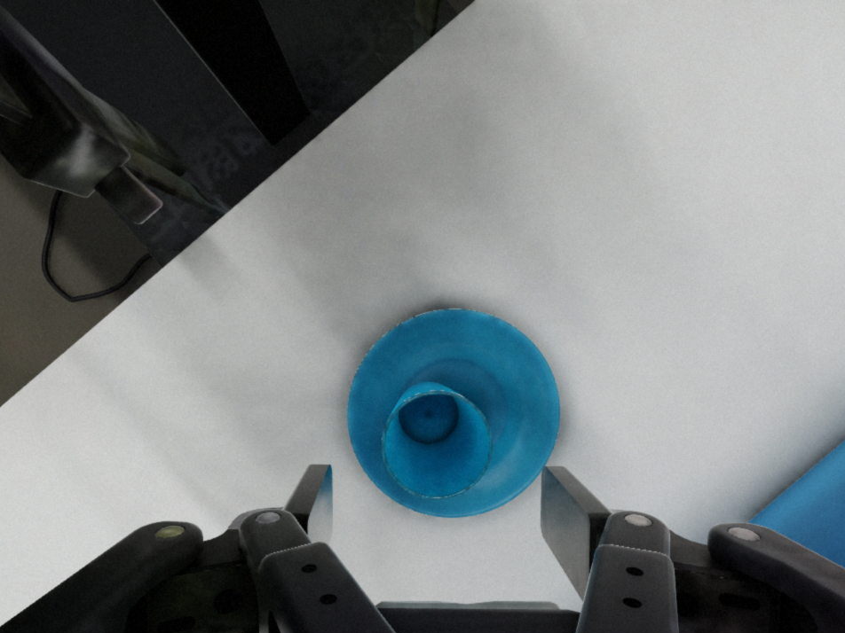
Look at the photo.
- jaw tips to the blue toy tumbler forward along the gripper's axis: 0.078 m.
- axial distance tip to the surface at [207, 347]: 0.085 m.
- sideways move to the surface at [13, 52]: Left 0.132 m.
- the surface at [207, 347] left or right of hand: Left.
